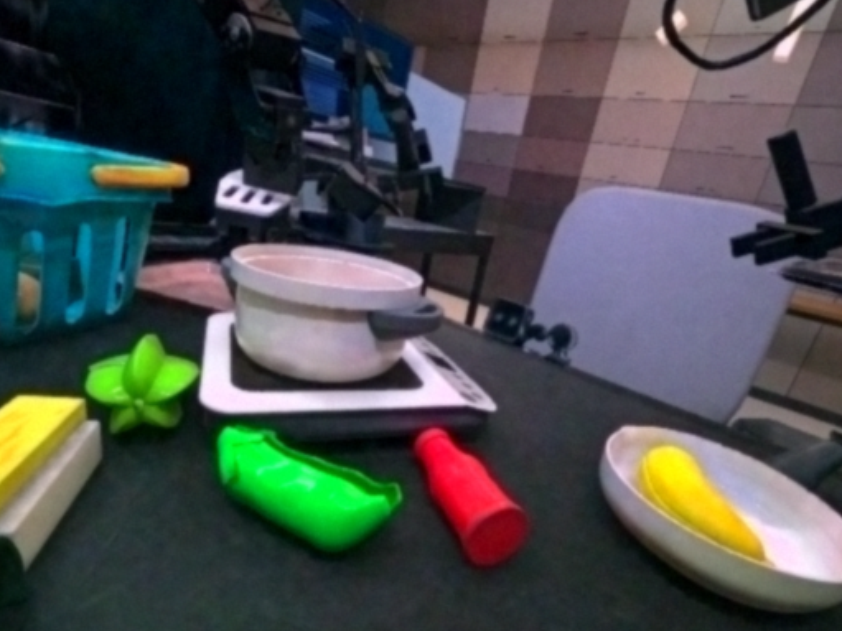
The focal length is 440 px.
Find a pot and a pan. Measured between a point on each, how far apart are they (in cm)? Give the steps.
Pot: at (294, 295), depth: about 22.2 cm
Pan: at (804, 536), depth: about 23.4 cm
Offset across the image: about 29.8 cm
Depth offset = 23.4 - 22.2 = 1.2 cm
Distance = sqrt(offset across the image^2 + depth offset^2) = sqrt(29.8^2 + 1.2^2) = 29.8 cm
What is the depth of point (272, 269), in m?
0.30
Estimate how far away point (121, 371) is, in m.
0.23
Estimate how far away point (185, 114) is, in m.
0.73
